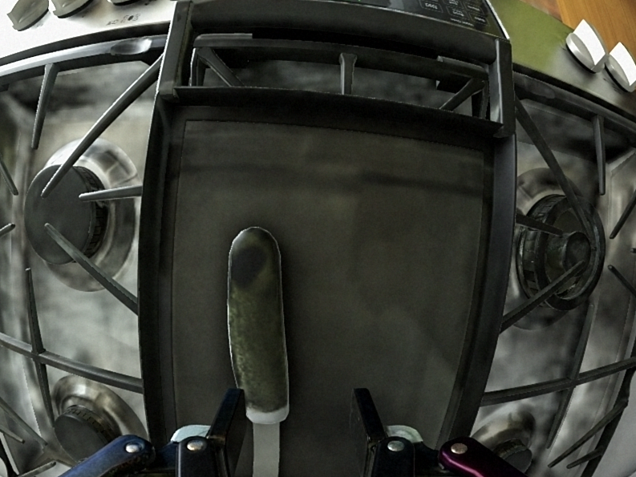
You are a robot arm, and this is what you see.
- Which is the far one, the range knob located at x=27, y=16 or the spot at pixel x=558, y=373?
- the spot at pixel x=558, y=373
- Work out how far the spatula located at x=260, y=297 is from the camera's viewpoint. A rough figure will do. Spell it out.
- sixteen centimetres
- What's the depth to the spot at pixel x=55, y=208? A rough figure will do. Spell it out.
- twenty-two centimetres
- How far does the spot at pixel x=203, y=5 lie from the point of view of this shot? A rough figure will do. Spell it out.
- fifteen centimetres
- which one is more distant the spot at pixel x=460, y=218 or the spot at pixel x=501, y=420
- the spot at pixel x=501, y=420
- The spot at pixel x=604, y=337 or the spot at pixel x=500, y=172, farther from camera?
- the spot at pixel x=604, y=337
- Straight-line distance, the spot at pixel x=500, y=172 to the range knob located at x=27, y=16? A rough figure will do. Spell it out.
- forty-four centimetres
